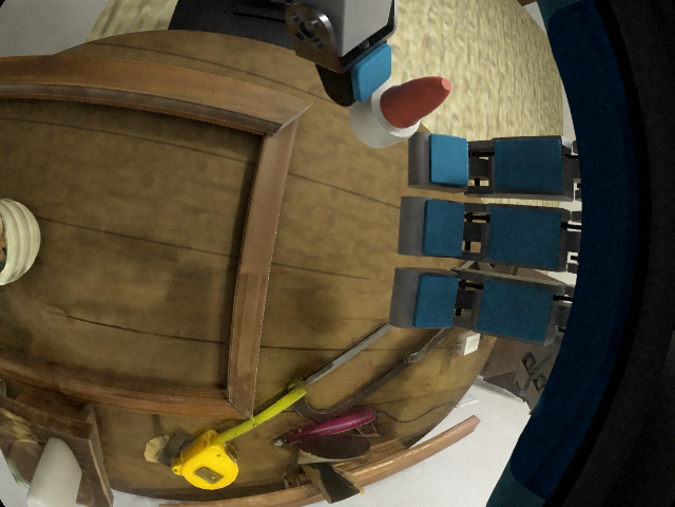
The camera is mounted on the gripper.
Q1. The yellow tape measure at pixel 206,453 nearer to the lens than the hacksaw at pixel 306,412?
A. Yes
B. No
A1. A.

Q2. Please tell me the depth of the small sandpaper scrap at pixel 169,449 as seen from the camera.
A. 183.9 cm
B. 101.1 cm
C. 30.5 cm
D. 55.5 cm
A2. C.

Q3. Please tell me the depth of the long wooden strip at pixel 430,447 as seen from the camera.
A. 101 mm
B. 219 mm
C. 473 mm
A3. C.

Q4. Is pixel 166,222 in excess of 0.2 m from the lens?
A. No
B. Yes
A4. B.

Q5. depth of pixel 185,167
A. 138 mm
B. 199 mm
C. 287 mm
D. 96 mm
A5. C.

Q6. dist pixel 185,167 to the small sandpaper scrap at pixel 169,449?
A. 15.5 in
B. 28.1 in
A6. A.

